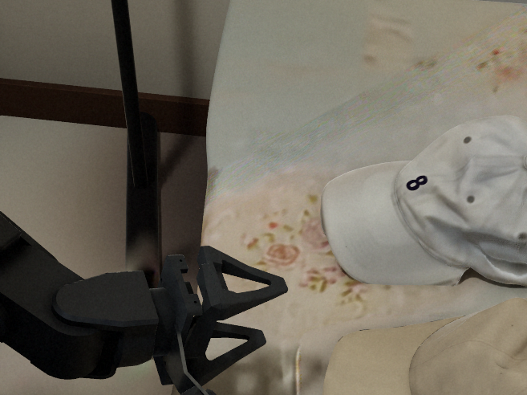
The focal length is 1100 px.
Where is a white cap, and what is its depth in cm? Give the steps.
Pixel: (447, 203)
Endpoints: (456, 284), (461, 124)
Size in the image = √((461 - 456)² + (284 - 124)²) = 160 px
Physical size ≈ 16.3 cm
Depth = focal length × physical size / size in the image = 1100 × 16.3 / 160 = 112.1 cm
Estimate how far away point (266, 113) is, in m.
1.291
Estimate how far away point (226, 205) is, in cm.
119.0
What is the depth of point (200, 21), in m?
1.837
